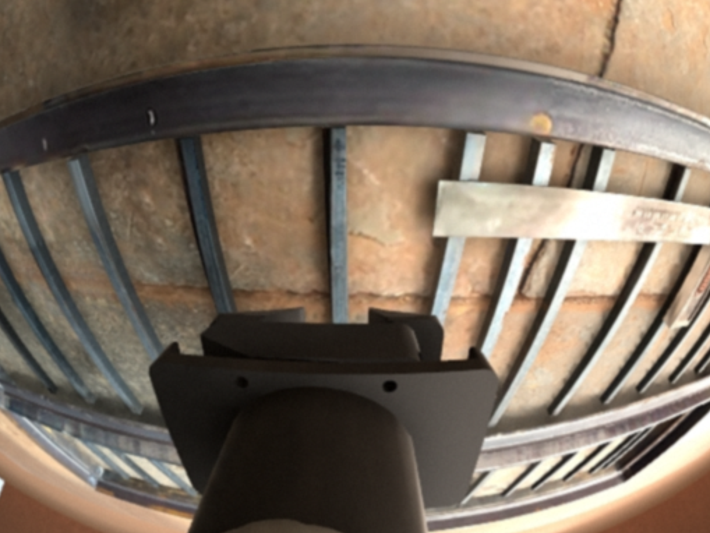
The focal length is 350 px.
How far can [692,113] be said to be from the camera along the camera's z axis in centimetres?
9.3

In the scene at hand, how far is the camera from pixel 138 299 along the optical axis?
22.9 centimetres

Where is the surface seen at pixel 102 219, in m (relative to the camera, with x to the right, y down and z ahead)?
(-0.164, -0.029, 0.183)

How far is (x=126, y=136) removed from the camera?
13.1 cm

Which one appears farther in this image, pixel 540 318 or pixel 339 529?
pixel 540 318

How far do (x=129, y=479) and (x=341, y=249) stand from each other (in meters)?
0.746

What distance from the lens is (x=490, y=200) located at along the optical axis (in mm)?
171

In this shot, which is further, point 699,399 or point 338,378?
point 699,399

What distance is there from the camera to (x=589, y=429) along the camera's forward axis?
1.076ft

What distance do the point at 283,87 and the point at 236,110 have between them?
0.074ft

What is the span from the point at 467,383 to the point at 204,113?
14.2 cm

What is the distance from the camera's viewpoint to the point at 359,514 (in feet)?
0.172

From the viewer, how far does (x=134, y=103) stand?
0.123 meters

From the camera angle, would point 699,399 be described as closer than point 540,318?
No

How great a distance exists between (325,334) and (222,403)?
3.9 cm

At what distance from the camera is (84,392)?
31.2 cm

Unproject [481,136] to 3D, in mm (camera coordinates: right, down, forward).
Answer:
(62, -63, 154)

